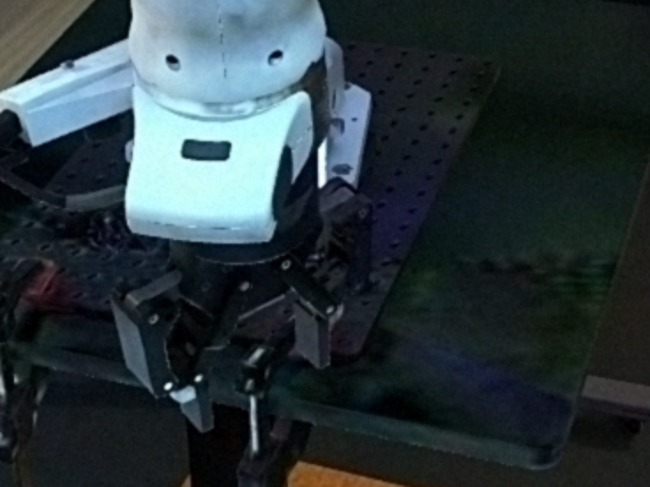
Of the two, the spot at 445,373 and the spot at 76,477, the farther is the spot at 76,477.
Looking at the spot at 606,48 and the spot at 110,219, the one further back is the spot at 606,48.
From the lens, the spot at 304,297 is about 0.80 m away.
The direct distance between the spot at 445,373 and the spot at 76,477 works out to 1.24 m.
